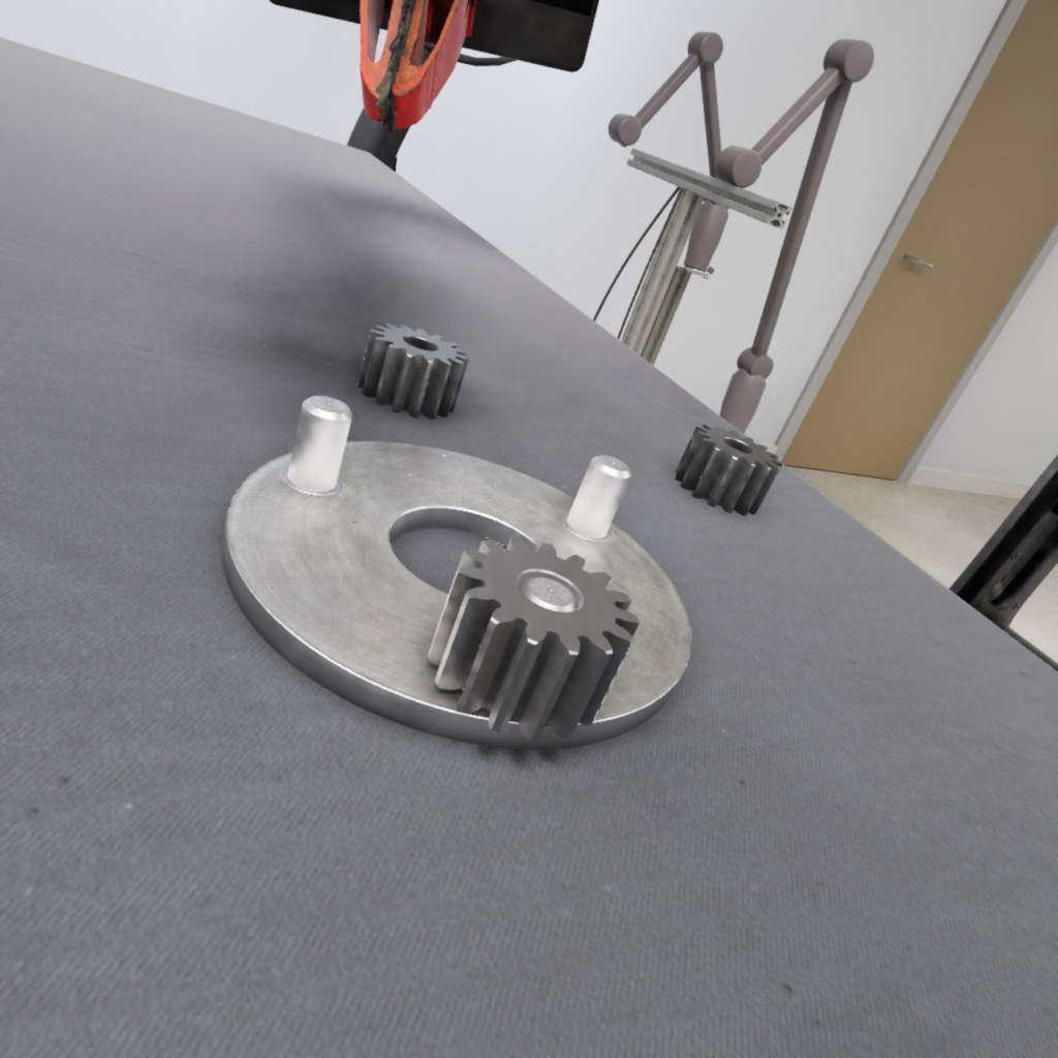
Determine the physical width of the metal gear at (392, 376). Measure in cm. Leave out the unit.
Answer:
4.2
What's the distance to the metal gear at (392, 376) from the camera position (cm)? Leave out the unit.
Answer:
31.6
